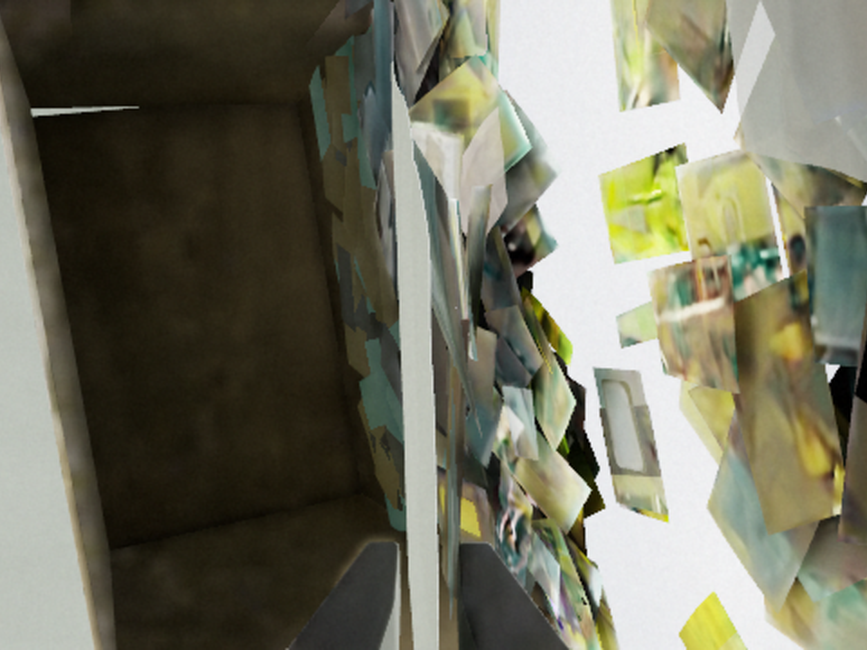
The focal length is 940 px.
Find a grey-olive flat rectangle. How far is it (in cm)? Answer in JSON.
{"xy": [618, 421], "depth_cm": 27.5}
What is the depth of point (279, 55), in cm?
46.1
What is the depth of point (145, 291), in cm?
54.8
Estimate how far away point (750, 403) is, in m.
0.187
